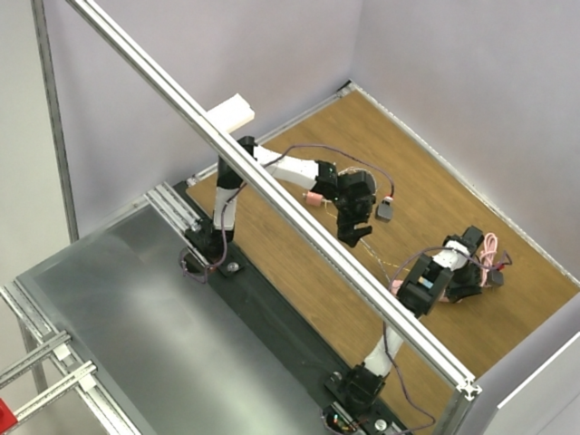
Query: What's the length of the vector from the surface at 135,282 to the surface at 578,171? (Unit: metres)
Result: 1.26
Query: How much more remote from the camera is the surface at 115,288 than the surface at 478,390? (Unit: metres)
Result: 1.20
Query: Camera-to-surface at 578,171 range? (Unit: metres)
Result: 2.63
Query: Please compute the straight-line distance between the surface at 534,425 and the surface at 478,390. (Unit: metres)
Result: 0.86
